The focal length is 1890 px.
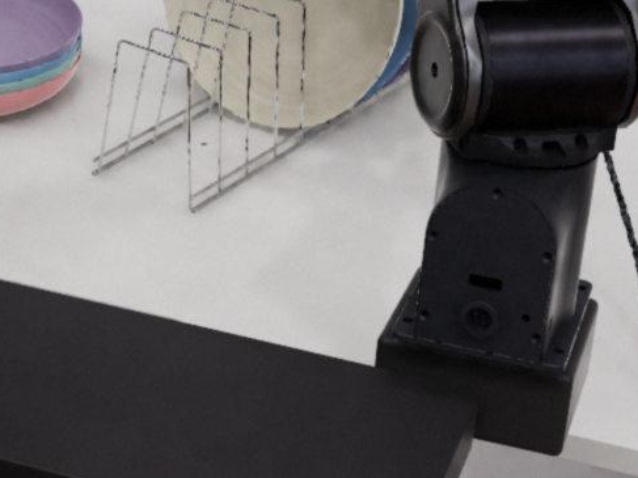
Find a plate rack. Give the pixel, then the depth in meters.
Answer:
(112,164), 1.317 meters

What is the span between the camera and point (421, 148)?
54.69 inches

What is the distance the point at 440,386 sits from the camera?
877mm

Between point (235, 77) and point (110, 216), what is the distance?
0.690 ft

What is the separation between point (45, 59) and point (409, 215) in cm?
29.2

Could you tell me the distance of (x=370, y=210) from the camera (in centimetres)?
129.5

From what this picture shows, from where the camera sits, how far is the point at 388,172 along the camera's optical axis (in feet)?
4.427

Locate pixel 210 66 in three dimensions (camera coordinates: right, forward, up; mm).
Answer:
(-82, 1422, 131)

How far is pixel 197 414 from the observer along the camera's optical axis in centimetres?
83.9

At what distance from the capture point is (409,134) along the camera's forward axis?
1410mm

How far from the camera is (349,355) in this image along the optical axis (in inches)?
44.28

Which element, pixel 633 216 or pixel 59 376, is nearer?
pixel 59 376

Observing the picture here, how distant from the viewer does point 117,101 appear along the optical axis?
142.0 centimetres

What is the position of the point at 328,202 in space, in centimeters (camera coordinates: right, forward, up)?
(0.6, 130.0, 2.5)

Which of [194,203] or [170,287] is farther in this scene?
[194,203]

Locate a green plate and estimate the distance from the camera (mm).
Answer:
(47, 75), 1366 mm

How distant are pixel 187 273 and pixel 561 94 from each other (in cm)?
41.6

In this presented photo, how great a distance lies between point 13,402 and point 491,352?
216 mm

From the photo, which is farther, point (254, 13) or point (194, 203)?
point (254, 13)
